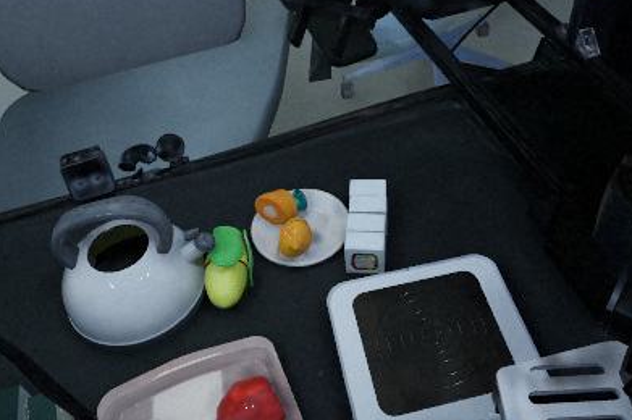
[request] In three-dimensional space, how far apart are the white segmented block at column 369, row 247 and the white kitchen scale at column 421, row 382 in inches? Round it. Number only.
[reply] 5
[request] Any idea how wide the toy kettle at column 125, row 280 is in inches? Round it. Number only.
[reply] 5
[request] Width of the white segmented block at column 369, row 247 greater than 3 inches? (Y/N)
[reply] N.
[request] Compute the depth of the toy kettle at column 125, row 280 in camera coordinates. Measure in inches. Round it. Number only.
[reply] 20
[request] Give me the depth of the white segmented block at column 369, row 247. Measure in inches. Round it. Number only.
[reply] 22
